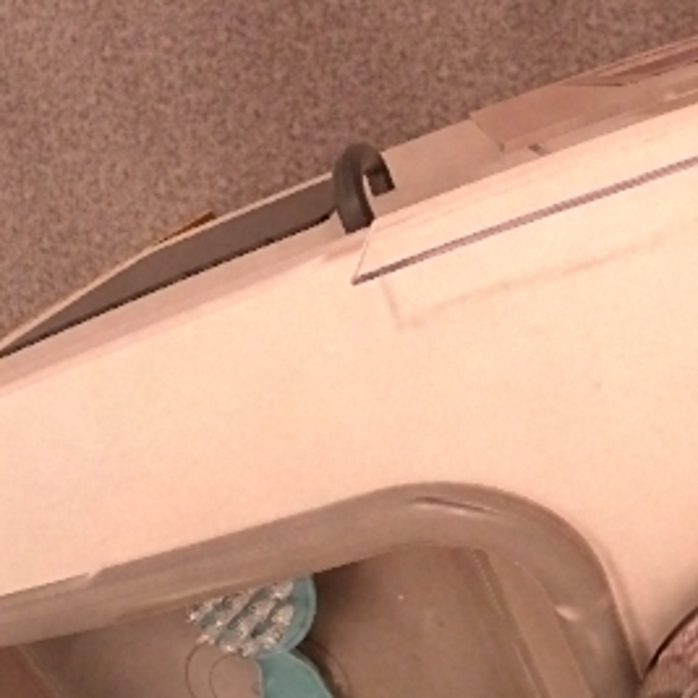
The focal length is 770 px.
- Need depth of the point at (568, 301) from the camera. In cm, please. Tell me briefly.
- The point at (568, 301) appears at a camera distance of 13.7 centimetres.
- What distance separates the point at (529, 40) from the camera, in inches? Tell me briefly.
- The point at (529, 40) appears at a camera distance of 27.5 inches.
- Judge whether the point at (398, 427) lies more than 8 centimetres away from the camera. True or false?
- True.
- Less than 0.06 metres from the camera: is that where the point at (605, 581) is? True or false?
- False.
